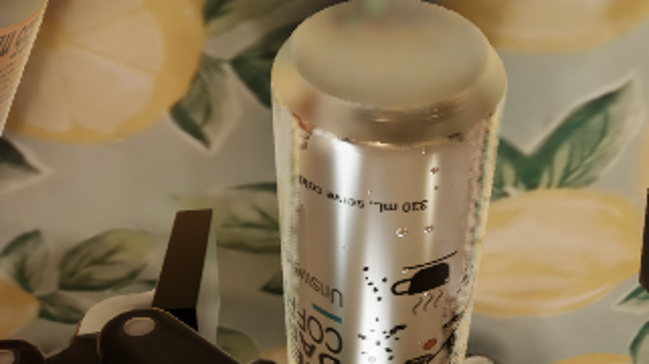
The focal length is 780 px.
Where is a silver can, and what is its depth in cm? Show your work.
Pixel: (379, 304)
Endpoints: (279, 199), (485, 231)
Size in pixels = √((485 − 279)² + (231 − 199)²) = 208 px
Actual size ≈ 5.2 cm
Distance from the camera = focal length × actual size / size in pixels = 780 × 5.2 / 208 = 19.5 cm
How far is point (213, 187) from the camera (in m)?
0.245
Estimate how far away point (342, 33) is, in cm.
20.0
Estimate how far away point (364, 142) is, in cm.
16.8
